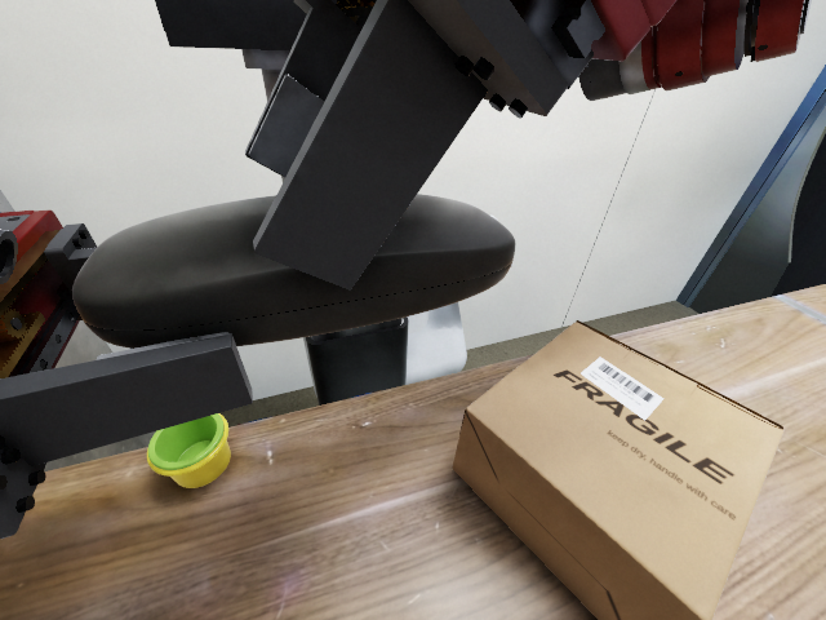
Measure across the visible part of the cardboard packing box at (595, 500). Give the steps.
Actual size ≈ 17.6 cm
Opposite edges: (556, 577), (665, 364)
Size in pixels = sqrt((665 - 556)^2 + (577 - 364)^2) = 239 px
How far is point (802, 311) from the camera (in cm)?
50.2
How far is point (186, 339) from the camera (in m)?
0.112
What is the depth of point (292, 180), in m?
0.080
